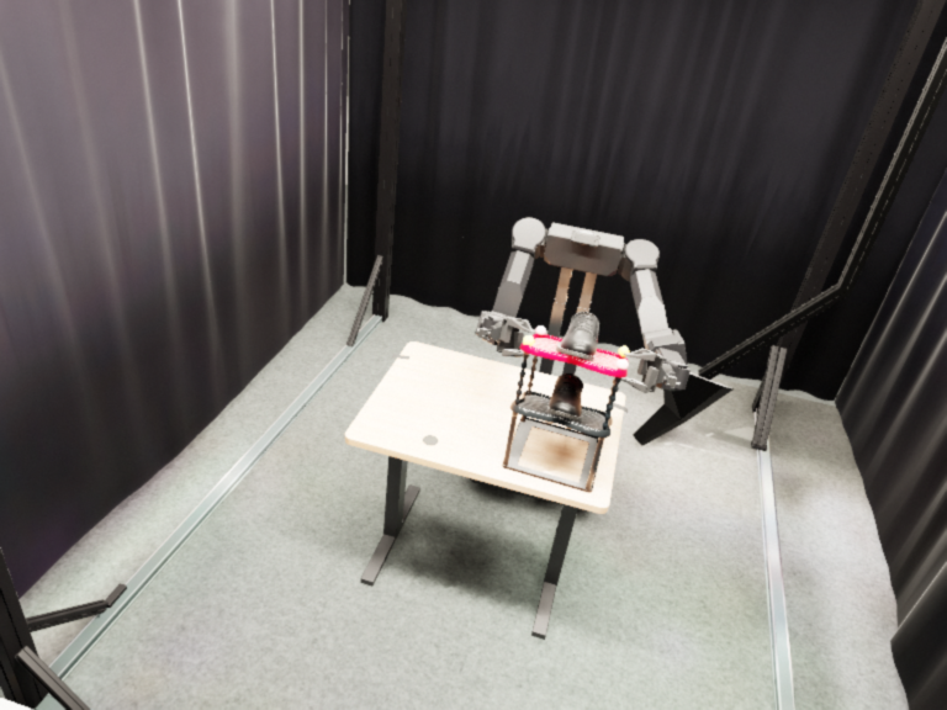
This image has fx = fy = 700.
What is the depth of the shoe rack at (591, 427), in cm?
209.3
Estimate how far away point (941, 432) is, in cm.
263.6
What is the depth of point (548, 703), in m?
2.190
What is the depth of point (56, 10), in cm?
179.5
